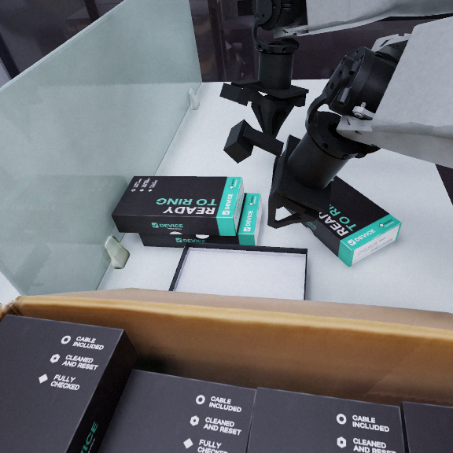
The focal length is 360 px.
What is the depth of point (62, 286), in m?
0.477
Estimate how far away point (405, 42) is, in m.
0.313
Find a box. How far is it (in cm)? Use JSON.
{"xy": [152, 197], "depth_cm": 60.3}
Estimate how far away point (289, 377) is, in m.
0.347
